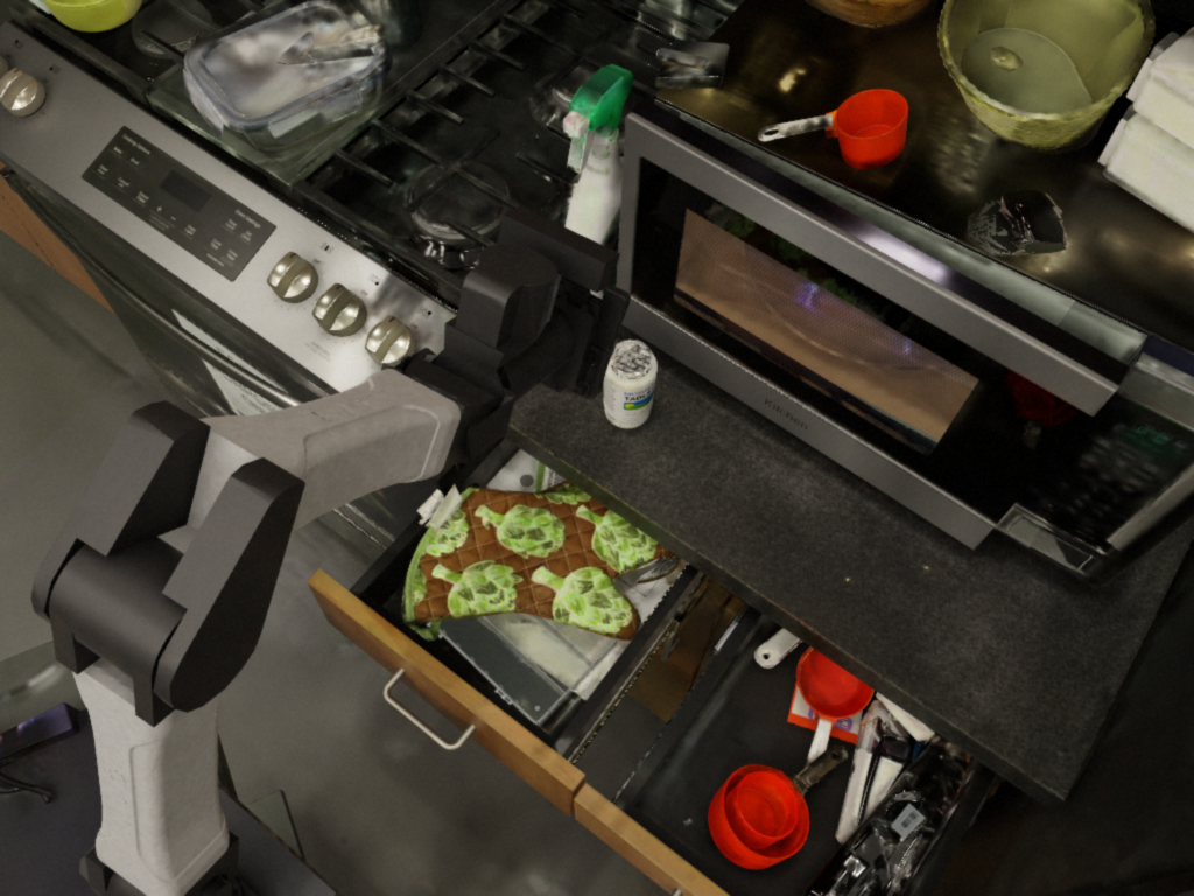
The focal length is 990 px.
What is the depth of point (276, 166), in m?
1.082
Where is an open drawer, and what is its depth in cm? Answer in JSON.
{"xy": [478, 705], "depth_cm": 94.9}
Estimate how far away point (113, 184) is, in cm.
112.6
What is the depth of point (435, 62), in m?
1.166
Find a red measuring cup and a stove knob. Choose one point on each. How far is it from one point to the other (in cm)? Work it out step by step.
Red measuring cup: pixel (770, 856), depth ≈ 95.2 cm
Stove knob: pixel (349, 312), depth ≈ 101.4 cm
Difference across the image ≈ 68.1 cm
Depth difference = 101.4 − 95.2 = 6.2 cm
Total distance = √(difference across the image² + depth difference²) = √(68.1² + 6.2²) = 68.4 cm
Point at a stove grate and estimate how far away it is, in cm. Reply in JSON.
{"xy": [418, 100], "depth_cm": 114.0}
